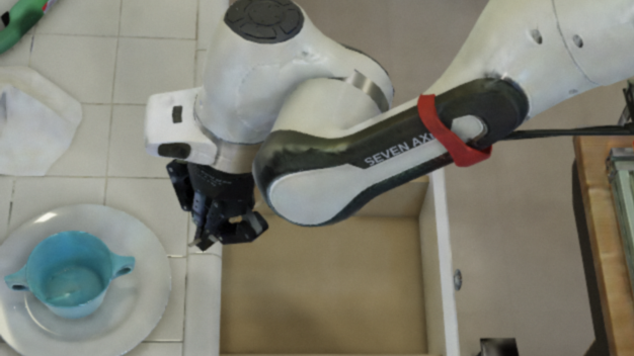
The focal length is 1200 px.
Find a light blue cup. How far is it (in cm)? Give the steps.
Location: (85, 260)
Opposite edges: (49, 308), (90, 233)
Size in the image = √((90 - 49)² + (308 - 233)²) = 85 px
Physical size ≈ 9.9 cm
Depth = focal length · physical size / size in the image = 1200 · 9.9 / 85 = 139.8 cm
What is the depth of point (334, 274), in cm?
169.0
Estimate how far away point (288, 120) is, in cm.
105.1
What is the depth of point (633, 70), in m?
0.948
